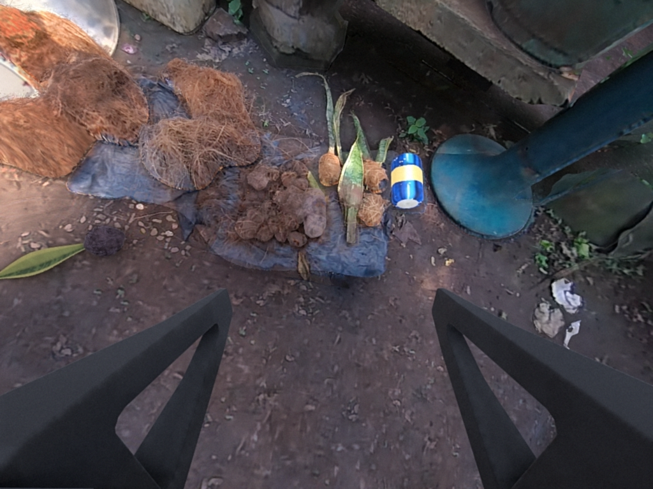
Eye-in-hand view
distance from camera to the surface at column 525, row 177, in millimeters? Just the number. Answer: 547
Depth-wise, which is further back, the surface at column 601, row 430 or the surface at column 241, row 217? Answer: surface at column 241, row 217
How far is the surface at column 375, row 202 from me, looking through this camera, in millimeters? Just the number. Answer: 549
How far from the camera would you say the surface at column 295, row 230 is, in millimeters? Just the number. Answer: 518
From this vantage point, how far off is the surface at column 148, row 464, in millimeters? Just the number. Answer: 80
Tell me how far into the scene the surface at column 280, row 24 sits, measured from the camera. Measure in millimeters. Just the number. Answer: 564
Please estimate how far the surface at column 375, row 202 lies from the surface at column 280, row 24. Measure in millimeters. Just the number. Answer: 429
